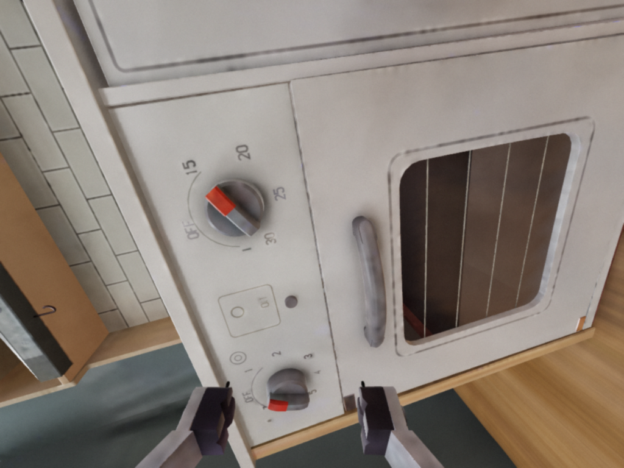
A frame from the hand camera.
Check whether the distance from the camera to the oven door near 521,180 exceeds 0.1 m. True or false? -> True.
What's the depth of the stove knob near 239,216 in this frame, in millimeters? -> 154 mm.
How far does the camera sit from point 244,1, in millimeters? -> 141 mm.
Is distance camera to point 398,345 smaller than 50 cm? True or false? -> True.
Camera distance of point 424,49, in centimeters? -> 16.6 cm.
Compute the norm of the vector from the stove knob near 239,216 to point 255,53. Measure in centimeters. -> 10.1 cm.
